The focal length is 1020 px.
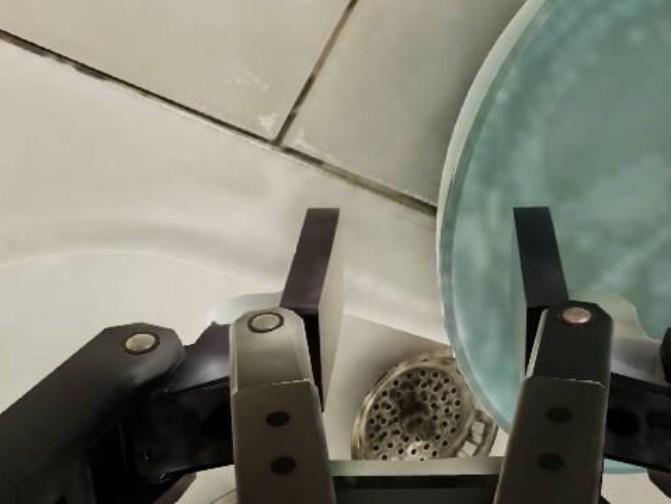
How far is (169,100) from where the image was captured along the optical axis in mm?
210

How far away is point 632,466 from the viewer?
0.244 meters

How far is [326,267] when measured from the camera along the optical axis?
7.19 inches

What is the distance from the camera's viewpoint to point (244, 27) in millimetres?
207

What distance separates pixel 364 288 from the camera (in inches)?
9.77

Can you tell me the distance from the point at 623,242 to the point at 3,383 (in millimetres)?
291

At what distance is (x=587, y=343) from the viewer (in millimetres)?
152

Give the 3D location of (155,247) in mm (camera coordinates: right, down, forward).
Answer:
(-39, -1, 227)

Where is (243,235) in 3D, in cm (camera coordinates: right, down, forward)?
(-2.0, -0.4, 22.9)

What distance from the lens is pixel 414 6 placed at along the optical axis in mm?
218

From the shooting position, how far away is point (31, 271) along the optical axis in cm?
43.3

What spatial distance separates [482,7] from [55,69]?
0.303ft

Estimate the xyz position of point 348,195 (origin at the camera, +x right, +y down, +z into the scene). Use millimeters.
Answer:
(3, -13, 234)

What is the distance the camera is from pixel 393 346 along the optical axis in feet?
1.710
